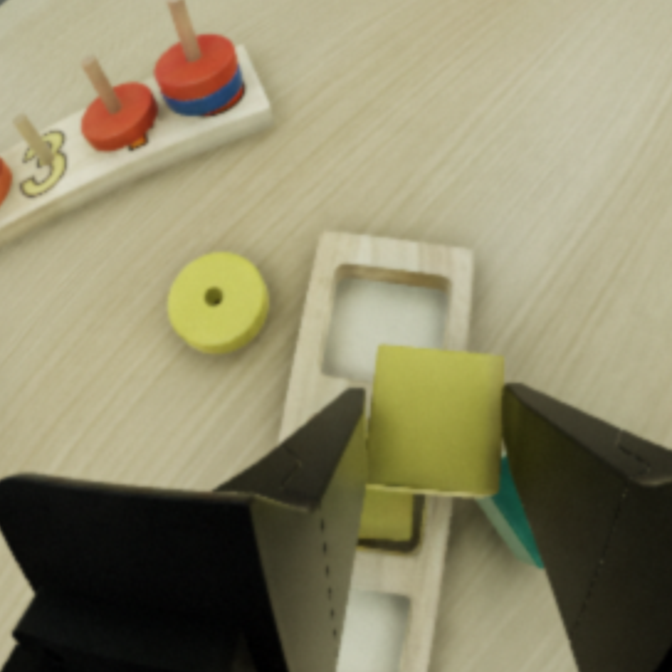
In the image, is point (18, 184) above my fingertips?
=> Yes.
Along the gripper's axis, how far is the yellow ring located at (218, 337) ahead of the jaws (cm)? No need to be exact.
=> Around 5 centimeters.
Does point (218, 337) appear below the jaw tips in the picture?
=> No.
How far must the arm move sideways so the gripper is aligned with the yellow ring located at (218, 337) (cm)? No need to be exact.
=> 6 centimeters left.
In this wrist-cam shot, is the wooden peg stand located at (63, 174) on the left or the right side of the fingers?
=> Left.
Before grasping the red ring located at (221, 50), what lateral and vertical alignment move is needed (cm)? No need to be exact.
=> 8 centimeters left; 10 centimeters up.
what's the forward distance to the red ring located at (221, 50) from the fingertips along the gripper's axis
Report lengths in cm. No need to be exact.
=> Around 11 centimeters.
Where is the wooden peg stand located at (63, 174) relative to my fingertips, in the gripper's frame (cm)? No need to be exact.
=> 15 centimeters left; 6 centimeters up; 10 centimeters forward.
